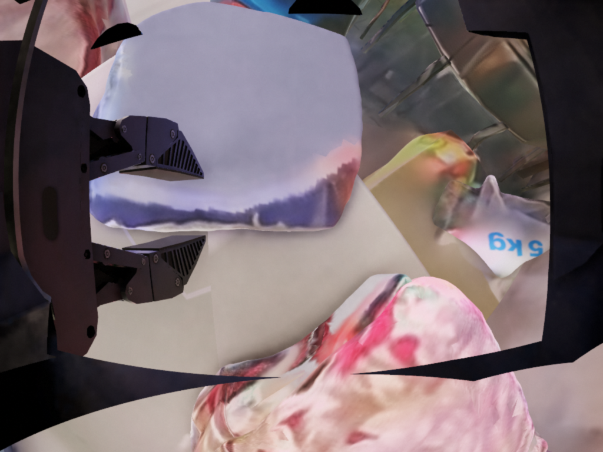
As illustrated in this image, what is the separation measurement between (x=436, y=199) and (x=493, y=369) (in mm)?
610

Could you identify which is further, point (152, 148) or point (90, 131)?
point (152, 148)

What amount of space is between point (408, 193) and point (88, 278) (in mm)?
559

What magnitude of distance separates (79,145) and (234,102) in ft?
0.621

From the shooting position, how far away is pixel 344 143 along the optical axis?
9.86 inches

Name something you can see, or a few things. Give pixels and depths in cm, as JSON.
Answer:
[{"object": "white carrier bag", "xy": [520, 225], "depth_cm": 49.3}]

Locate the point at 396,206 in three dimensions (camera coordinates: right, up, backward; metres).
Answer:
(0.178, 0.037, -0.542)

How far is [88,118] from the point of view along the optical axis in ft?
0.219

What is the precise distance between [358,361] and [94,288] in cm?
13.1

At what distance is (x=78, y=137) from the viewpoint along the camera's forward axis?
6.4 centimetres

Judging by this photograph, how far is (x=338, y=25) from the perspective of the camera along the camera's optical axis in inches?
30.02

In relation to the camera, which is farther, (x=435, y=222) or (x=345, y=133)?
(x=435, y=222)

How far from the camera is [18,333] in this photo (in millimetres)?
12

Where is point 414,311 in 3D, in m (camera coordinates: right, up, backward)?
(0.066, -0.049, -0.160)

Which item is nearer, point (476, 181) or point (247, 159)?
point (247, 159)

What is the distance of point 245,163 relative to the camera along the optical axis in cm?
23.1

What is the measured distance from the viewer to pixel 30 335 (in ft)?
0.041

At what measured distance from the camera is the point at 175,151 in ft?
0.509
